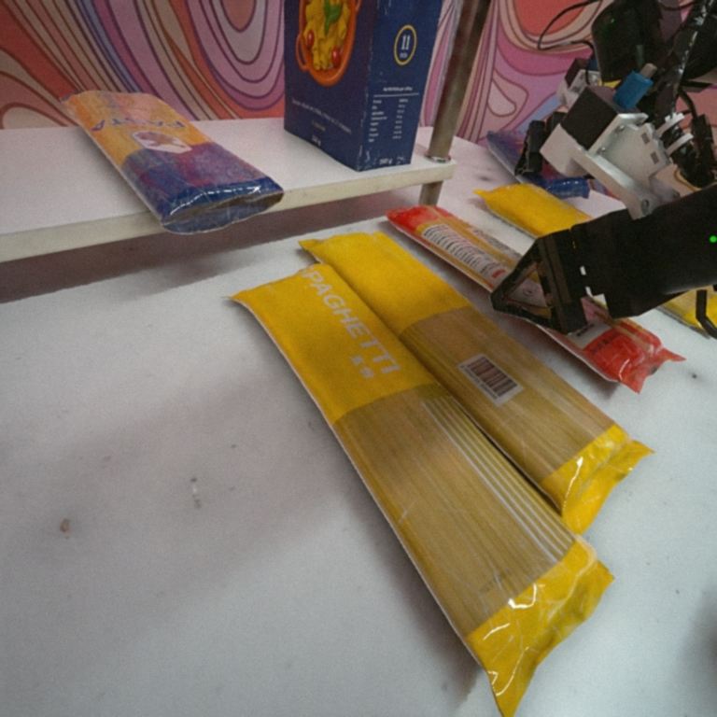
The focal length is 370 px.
In this image, the depth of the yellow pasta bag near <435, 476> is roughly 176mm.
The yellow pasta bag near <435, 476> and point <276, 399> sit about 109mm from each other.
Checking point <623, 537> against point <293, 114>, the one with less depth is point <623, 537>.
Point <276, 399> is at a depth of 231mm.
From the lens, point <231, 335> is about 266mm away.
Looking at point <175, 383> and point <475, 588>, what sits nearer the lens is point <475, 588>.
Seen from the camera, point <120, 554> lies at a depth of 162mm.
The actual distance between point <293, 114> and point <120, 554> is close to 421mm.
